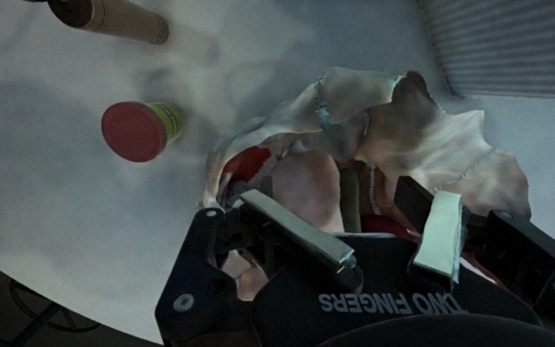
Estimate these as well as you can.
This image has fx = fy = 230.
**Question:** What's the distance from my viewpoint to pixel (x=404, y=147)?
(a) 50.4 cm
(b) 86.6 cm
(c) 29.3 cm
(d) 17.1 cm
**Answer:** d

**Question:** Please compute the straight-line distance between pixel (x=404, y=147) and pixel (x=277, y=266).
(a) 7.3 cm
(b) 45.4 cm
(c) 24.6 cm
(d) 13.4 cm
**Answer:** d

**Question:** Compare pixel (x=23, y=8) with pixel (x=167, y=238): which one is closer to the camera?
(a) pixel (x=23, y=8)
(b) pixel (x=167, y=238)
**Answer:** a

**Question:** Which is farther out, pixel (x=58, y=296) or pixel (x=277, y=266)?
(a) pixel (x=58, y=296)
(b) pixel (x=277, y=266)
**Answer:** a

